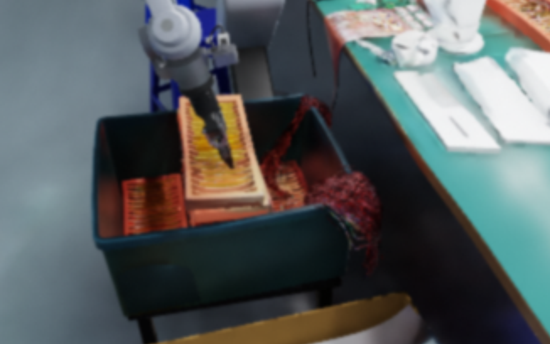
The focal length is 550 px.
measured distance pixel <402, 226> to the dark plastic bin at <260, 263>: 86 cm
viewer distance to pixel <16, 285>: 173 cm
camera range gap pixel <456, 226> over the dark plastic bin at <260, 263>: 73 cm
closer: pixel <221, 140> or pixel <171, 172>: pixel <221, 140>
